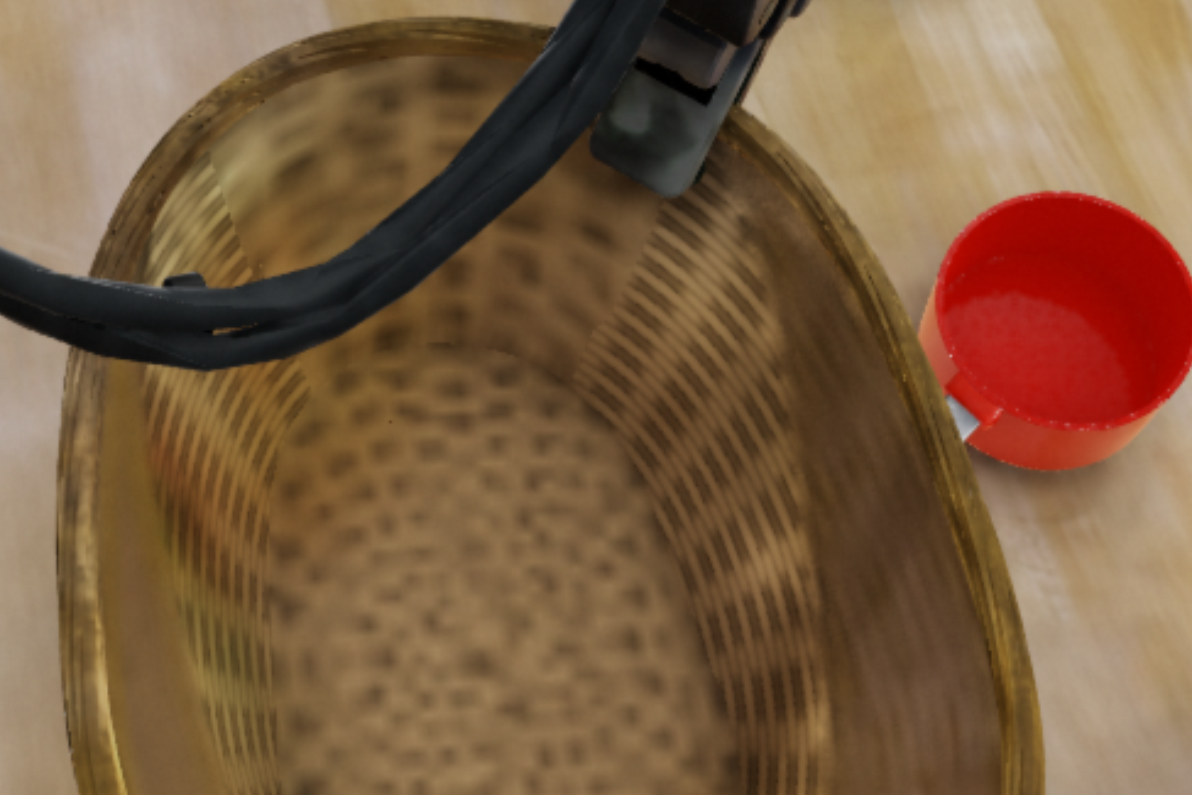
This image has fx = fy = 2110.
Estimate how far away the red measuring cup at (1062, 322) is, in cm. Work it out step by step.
True size ≈ 7.9 cm
Endpoints: (995, 457), (1121, 205)
Apparent size = sqrt((1121 - 995)^2 + (457 - 205)^2) = 282 px
Distance = focal length * true size / apparent size = 2110 * 7.9 / 282 = 59.1 cm
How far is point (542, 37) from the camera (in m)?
0.412
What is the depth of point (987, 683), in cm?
37.8
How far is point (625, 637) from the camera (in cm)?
42.6
